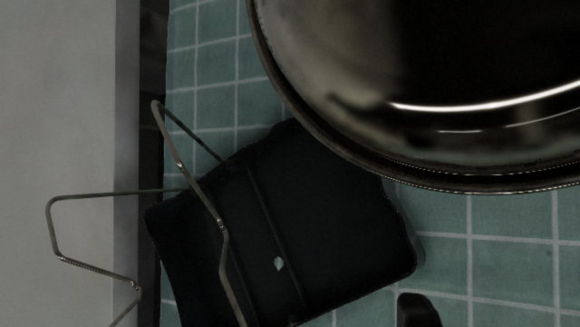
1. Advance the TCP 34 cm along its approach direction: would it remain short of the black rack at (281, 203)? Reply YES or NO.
NO
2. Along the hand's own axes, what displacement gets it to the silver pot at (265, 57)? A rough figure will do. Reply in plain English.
I can touch the silver pot at (265, 57) with my fingertips by moving 7 cm to the left, 6 cm up and 13 cm forward.
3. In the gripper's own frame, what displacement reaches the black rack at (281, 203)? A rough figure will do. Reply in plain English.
The hand-frame displacement from the fingertips to the black rack at (281, 203) is 7 cm to the left, 6 cm down and 25 cm forward.
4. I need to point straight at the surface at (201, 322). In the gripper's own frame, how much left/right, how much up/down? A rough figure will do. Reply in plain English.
To line the gripper up with the surface at (201, 322) in its own frame, it should move 14 cm to the left and 16 cm down.
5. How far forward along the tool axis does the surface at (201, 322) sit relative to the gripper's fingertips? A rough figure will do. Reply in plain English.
Ignoring sideways offset, the surface at (201, 322) is ahead of the fingertips along the gripper's axis by 24 cm.
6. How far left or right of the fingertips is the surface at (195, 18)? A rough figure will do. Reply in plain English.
The lateral move that lines the hand up with the surface at (195, 18) is 15 cm to the left.
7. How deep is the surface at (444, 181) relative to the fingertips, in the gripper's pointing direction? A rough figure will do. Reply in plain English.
Ignoring sideways offset, the surface at (444, 181) is ahead of the fingertips along the gripper's axis by 8 cm.
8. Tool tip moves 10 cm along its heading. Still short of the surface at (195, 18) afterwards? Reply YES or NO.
YES
